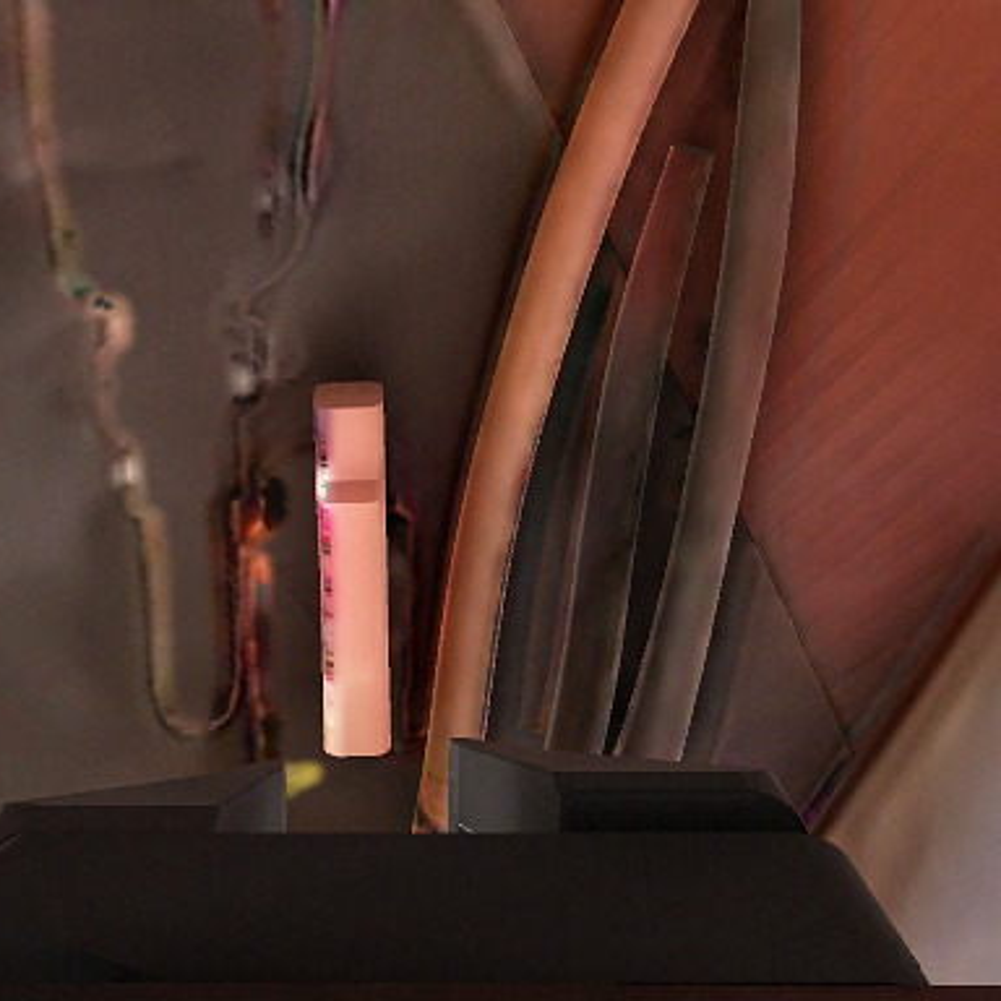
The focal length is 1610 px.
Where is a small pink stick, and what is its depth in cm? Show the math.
Position in the image: (361, 637)
Endpoints: (347, 383), (359, 755)
Apparent size = √((359 - 347)² + (755 - 383)²) = 372 px
Real size ≈ 6.0 cm
Distance from the camera = focal length · real size / apparent size = 1610 · 6.0 / 372 = 26.0 cm
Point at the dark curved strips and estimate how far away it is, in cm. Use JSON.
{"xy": [770, 24], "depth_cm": 21.3}
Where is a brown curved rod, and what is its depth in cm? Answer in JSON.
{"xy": [465, 660], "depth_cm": 25.7}
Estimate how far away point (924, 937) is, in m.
0.234
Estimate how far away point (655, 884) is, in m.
0.121
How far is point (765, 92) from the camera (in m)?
0.217
